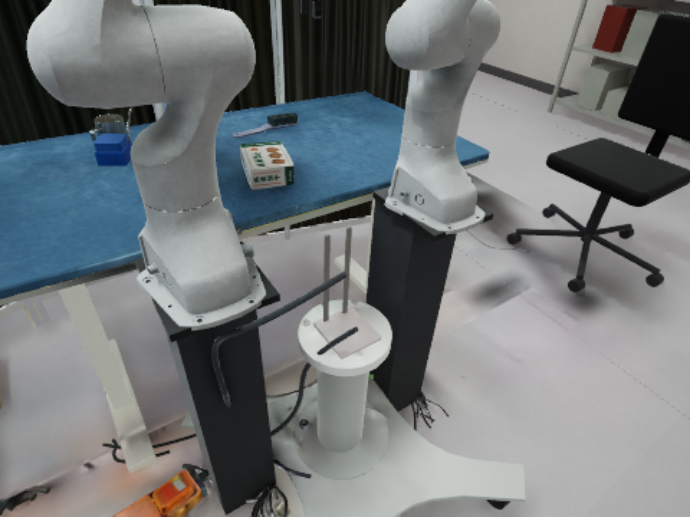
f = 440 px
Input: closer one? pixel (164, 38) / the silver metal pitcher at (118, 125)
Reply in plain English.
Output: Pixel (164, 38) is nearer the lens.
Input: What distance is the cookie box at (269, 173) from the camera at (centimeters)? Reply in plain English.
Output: That's 98.1 cm.
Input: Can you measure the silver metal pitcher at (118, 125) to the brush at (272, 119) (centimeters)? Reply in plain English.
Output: My estimate is 38.9 cm.
